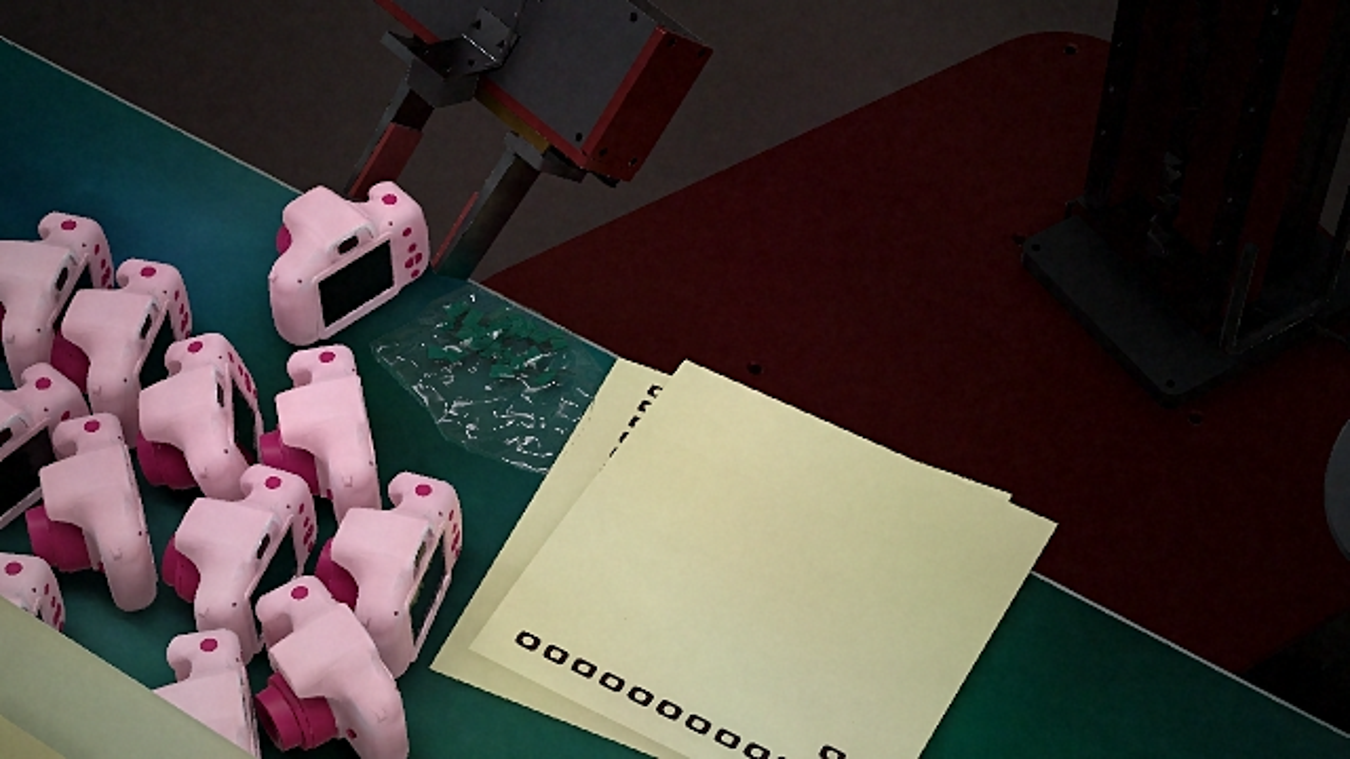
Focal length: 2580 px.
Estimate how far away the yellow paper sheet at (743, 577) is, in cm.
116.3
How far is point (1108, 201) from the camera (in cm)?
179.6
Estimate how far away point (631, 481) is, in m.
1.175
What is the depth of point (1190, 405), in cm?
175.6
